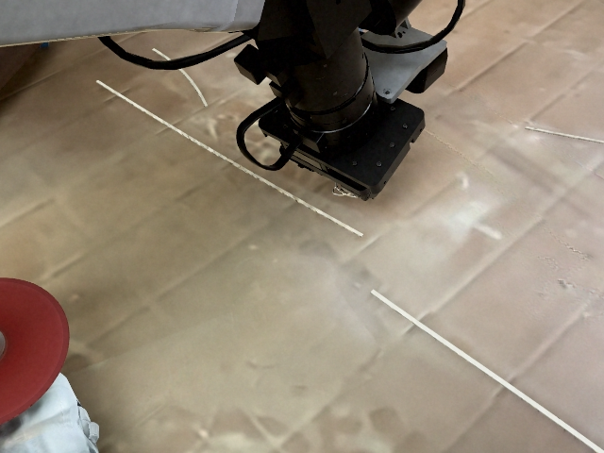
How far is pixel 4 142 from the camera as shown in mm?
629

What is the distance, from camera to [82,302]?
1.684 ft

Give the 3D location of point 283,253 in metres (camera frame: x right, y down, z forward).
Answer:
(-0.015, 0.022, 0.541)

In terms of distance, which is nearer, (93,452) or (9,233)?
(93,452)

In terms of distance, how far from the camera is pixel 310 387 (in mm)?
467

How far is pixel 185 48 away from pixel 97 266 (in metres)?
0.293

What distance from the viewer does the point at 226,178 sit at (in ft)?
1.952

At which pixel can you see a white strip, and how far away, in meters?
[433,335], 0.489 meters

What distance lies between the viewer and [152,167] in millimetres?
605

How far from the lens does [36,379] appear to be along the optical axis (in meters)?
0.382

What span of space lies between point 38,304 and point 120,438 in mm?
107

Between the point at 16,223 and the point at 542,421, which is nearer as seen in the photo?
the point at 542,421

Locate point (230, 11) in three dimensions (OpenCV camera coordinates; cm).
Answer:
(-3.0, -9.0, 27.9)

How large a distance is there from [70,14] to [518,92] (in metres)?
0.528

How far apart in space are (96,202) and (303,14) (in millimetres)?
331

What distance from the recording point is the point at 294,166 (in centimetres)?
60.4

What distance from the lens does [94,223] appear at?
1.850 ft

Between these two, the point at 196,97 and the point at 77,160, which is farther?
the point at 196,97
